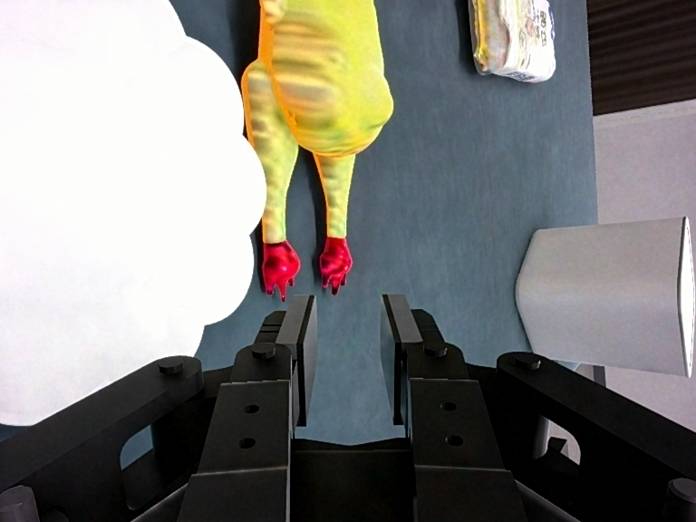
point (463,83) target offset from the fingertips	0.111 m right, 0.087 m up and 0.381 m forward
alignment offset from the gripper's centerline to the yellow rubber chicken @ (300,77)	0.022 m left and 0.078 m up
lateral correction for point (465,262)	right
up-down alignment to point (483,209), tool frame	0.033 m down
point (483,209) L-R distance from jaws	0.139 m right
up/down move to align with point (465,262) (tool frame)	0.074 m down
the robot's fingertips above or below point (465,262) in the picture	below
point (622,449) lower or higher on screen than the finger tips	lower
